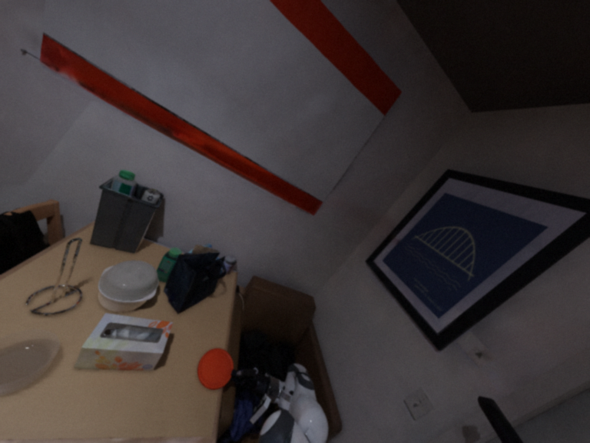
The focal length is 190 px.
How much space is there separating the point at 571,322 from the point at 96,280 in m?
1.812

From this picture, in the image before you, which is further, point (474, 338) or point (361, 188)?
point (361, 188)

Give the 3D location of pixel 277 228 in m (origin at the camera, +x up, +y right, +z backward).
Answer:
(-0.053, -0.125, -1.347)

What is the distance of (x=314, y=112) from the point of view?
1.033 metres

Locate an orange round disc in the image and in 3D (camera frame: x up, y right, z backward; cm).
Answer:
(210, 370), at (-64.7, -36.6, -80.9)

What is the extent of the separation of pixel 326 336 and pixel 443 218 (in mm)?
1143

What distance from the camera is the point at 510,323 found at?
27.62 inches

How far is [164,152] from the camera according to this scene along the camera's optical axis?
1.007 metres

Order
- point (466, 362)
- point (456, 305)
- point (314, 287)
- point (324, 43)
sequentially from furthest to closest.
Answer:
point (314, 287) > point (324, 43) > point (456, 305) > point (466, 362)

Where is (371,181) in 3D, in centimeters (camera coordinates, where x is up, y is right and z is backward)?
(28.0, 54.1, -131.4)

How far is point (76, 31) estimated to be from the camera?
75.2cm

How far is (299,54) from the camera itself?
0.906 metres

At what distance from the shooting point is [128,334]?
2.179 ft

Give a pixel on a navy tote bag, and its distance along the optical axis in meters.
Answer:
(193, 272), 0.884 meters

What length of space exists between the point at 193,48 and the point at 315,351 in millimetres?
1891

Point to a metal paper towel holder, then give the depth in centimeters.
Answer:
(56, 285), 67.4 centimeters

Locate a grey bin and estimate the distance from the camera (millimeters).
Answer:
(116, 214), 921 millimeters

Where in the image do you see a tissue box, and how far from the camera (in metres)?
(117, 337), 0.637 metres

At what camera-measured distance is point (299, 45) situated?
2.926ft

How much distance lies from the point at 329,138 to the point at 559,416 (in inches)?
55.39

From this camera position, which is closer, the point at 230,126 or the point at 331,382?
the point at 230,126

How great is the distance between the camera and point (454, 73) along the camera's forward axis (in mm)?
1047
